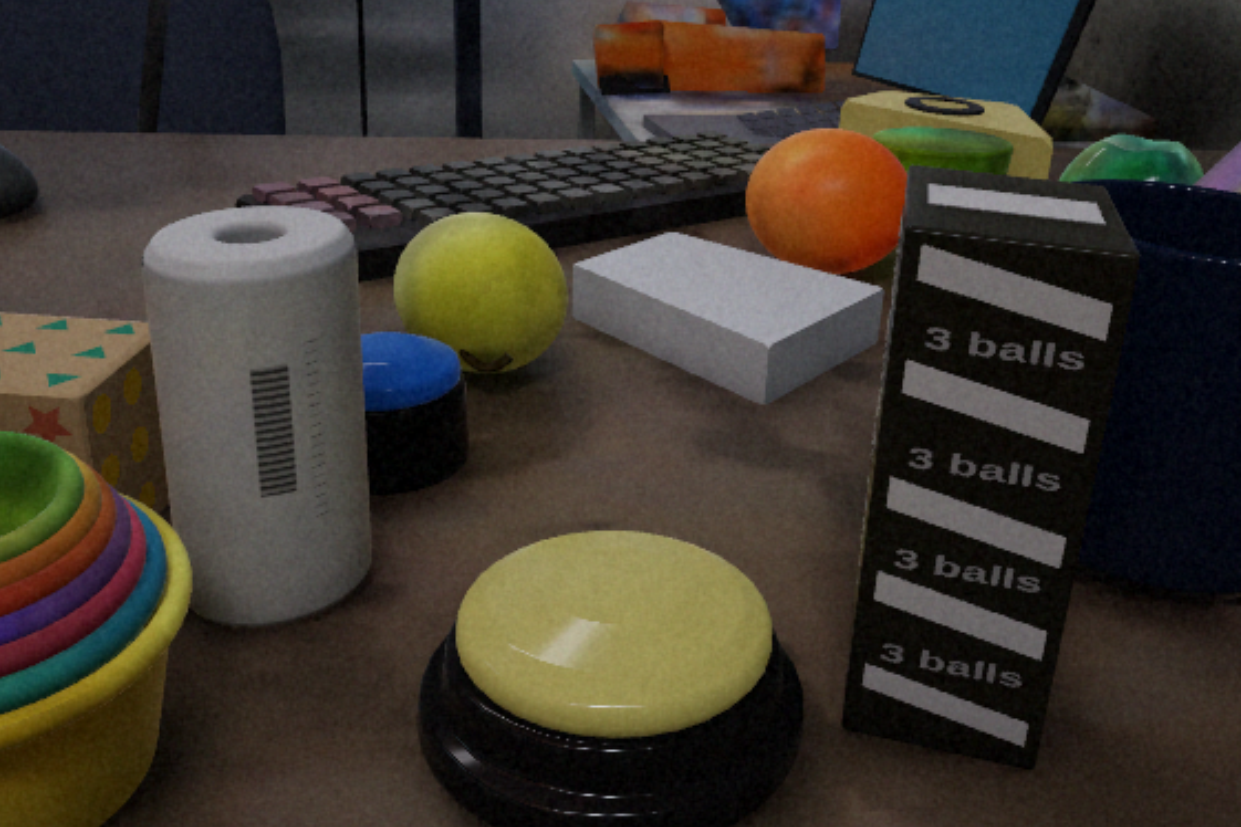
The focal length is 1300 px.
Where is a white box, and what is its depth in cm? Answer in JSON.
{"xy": [770, 308], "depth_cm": 49.2}
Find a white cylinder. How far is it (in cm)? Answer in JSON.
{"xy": [282, 452], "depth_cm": 30.8}
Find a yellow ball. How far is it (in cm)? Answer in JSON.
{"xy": [496, 321], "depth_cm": 44.6}
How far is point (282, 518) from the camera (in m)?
0.315
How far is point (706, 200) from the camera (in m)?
0.671
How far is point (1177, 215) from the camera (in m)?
0.383
